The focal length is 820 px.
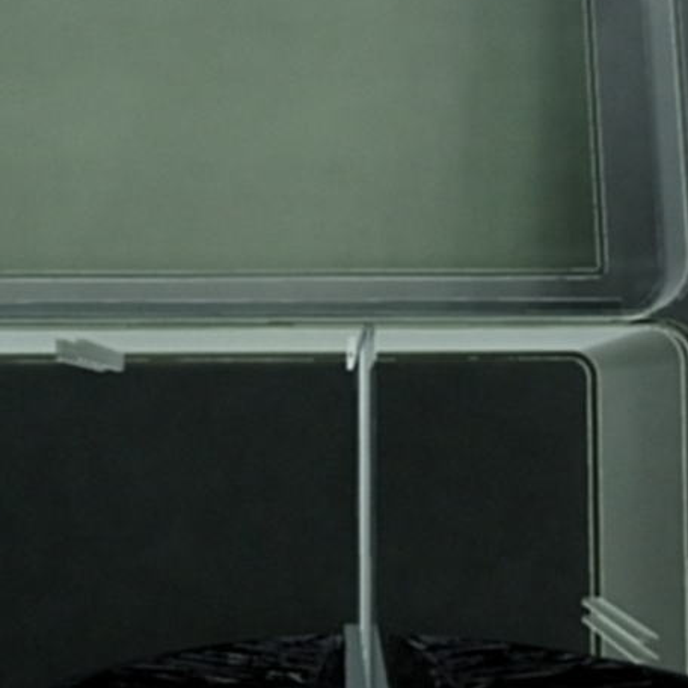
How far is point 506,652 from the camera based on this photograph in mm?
97

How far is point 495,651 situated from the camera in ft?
0.323

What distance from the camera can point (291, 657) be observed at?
3.58 inches

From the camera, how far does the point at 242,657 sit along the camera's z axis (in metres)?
0.092
